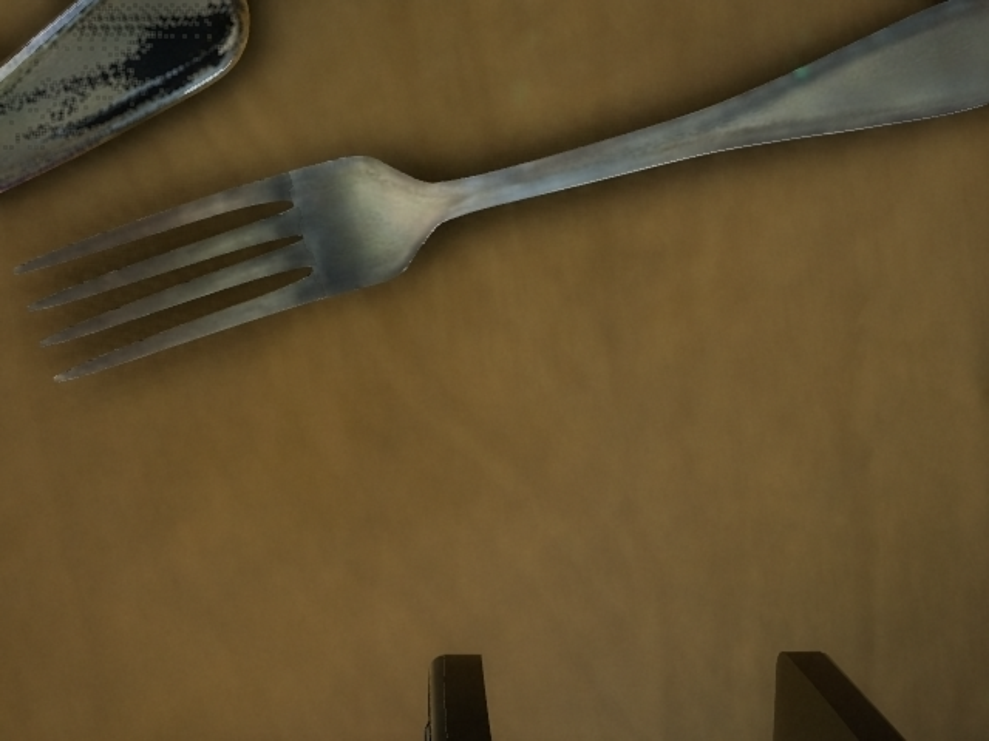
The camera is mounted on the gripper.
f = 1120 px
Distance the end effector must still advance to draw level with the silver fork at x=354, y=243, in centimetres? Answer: 6.9 centimetres
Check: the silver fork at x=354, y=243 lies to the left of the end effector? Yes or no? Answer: Yes
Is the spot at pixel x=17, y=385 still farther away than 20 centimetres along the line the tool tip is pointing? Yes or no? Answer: No
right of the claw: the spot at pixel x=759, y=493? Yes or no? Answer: Yes
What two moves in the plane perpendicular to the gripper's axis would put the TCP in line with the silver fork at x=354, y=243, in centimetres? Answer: Left: 4.3 centimetres, up: 6.7 centimetres
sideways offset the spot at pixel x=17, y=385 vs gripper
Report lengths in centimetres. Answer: Left: 10.9 centimetres
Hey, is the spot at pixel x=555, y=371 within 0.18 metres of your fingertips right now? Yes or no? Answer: Yes
